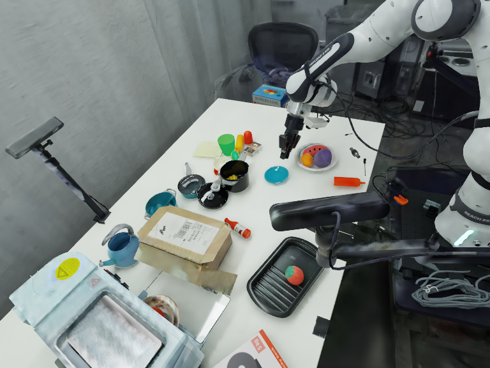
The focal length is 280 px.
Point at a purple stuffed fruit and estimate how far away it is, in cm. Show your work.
Location: (325, 155)
Edge pixels: (312, 158), (331, 158)
Size in pixels = 331 - 312 = 19 px
Real size ≈ 7.4 cm
Distance = focal length × real size / size in pixels = 280 × 7.4 / 19 = 109.1 cm
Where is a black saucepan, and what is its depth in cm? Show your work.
Location: (235, 186)
Edge pixels: (233, 160), (236, 192)
Size in pixels = √((236 - 233)² + (192 - 160)²) = 32 px
Real size ≈ 13.5 cm
Distance = focal length × real size / size in pixels = 280 × 13.5 / 32 = 118.1 cm
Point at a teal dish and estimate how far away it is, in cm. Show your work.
Location: (277, 172)
Edge pixels: (264, 175), (288, 175)
Size in pixels = 288 - 264 = 24 px
Real size ≈ 9.9 cm
Distance = focal length × real size / size in pixels = 280 × 9.9 / 24 = 115.5 cm
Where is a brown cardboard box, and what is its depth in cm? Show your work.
Location: (169, 228)
Edge pixels: (139, 230), (224, 258)
Size in pixels = √((224 - 139)² + (258 - 230)²) = 89 px
Real size ≈ 28.5 cm
Distance = focal length × real size / size in pixels = 280 × 28.5 / 89 = 89.7 cm
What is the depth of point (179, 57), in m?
1.669
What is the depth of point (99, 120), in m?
1.272
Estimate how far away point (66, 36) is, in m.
1.070
